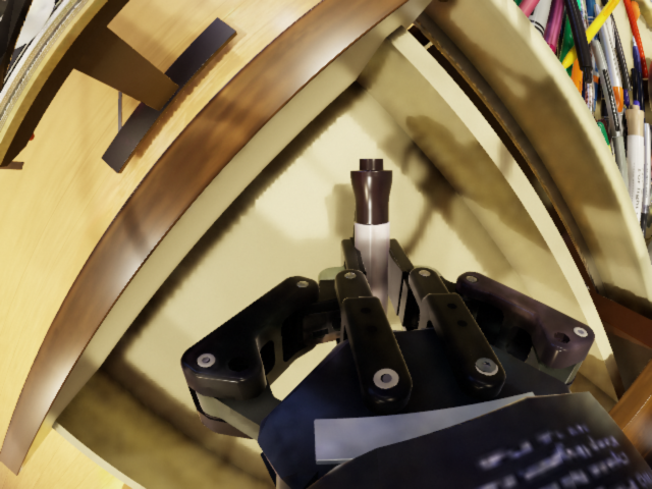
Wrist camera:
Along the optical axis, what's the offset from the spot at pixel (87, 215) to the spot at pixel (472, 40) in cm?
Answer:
approx. -93.7 centimeters
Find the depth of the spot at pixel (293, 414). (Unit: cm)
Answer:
approx. 6.8 centimeters
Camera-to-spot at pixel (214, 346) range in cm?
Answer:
approx. 8.5 centimeters
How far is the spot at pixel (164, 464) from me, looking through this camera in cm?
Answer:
approx. 18.8 centimeters
